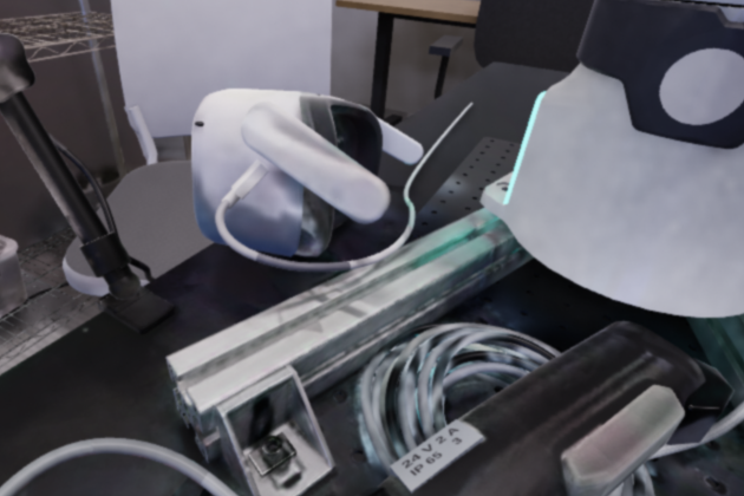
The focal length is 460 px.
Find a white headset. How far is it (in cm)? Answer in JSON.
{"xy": [269, 174], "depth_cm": 26.3}
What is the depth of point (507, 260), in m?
0.341
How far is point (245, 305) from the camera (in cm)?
32.1
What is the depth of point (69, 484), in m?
0.211
